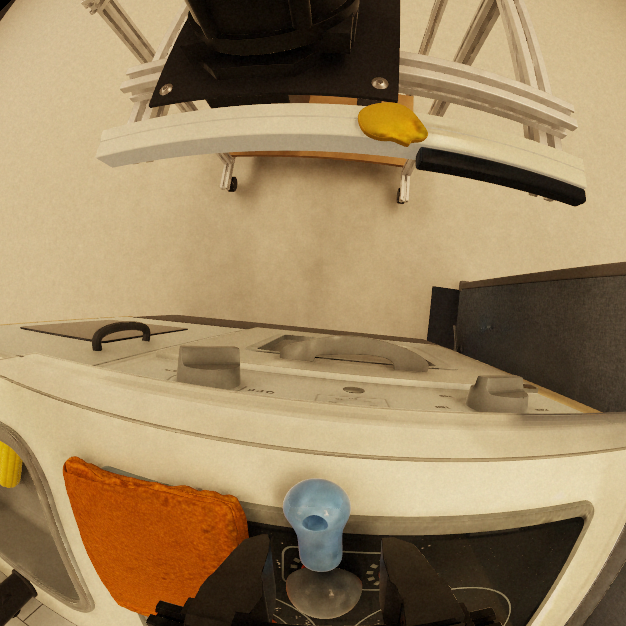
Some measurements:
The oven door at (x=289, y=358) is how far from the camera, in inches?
10.5 in

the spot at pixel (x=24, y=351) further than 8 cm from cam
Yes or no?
yes

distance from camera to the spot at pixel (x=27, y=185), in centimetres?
88.9 cm

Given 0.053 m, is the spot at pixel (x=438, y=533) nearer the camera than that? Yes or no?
no

